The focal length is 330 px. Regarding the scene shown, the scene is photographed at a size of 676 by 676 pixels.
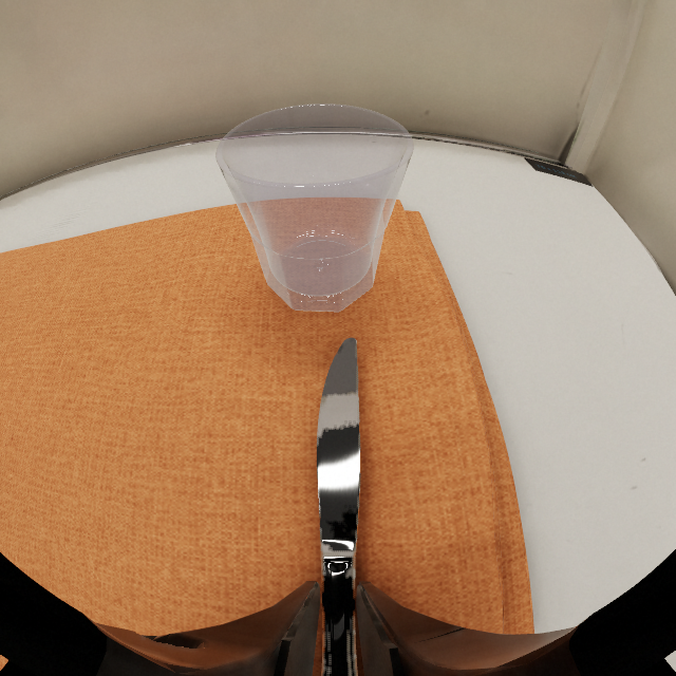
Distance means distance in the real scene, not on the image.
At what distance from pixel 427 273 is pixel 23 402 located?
0.901 ft

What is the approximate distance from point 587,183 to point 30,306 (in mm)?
652

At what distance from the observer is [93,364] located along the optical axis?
161 millimetres

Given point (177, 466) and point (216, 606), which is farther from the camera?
point (177, 466)

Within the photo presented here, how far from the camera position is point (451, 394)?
147 mm

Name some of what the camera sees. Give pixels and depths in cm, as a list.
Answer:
- silver table knife (345,490): 10.9 cm
- translucent drinking cup (299,222): 11.7 cm

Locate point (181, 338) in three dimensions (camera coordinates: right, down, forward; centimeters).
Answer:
(-8.8, 0.0, 17.1)

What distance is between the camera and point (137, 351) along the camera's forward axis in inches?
6.58

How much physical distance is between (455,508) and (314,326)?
0.116 m

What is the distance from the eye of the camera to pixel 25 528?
0.336 feet

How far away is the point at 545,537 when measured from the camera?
0.121 meters

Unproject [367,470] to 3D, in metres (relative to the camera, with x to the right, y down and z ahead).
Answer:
(0.012, 0.056, 0.132)

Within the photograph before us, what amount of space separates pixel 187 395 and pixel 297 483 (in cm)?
7.0

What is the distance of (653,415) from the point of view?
15.4 centimetres

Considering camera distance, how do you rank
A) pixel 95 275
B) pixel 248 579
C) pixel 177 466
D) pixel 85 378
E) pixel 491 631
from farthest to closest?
pixel 95 275
pixel 85 378
pixel 177 466
pixel 248 579
pixel 491 631

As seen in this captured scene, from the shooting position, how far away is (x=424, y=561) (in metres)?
0.103

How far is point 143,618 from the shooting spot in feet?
0.295
